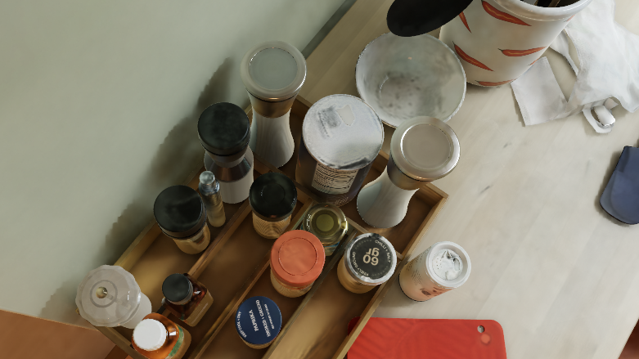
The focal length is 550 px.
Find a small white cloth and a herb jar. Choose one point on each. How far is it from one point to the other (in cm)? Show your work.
Small white cloth: pixel (603, 62), depth ≈ 71.5 cm
Herb jar: pixel (267, 201), depth ≈ 56.9 cm
Offset in the image plane ≈ 47.1 cm
Depth offset = 71.5 - 56.9 = 14.6 cm
Distance = sqrt(offset in the image plane^2 + depth offset^2) = sqrt(47.1^2 + 14.6^2) = 49.3 cm
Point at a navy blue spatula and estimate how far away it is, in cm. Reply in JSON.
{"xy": [638, 192], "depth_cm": 70.1}
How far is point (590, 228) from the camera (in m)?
0.70
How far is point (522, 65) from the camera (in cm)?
69.8
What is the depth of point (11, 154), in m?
0.35
